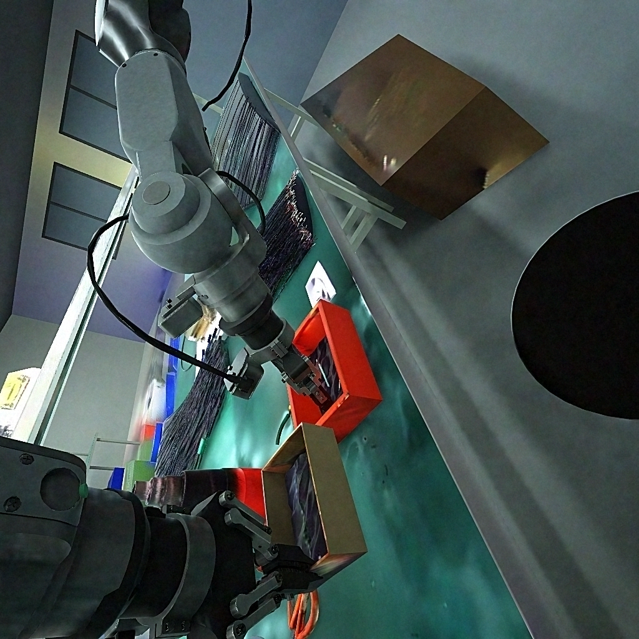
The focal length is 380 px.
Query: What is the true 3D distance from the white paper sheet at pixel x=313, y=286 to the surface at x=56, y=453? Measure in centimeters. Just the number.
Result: 59.4
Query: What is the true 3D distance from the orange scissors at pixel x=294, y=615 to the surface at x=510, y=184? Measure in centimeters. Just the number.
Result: 138.7
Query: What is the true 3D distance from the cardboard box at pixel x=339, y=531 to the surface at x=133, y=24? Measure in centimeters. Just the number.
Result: 60.5
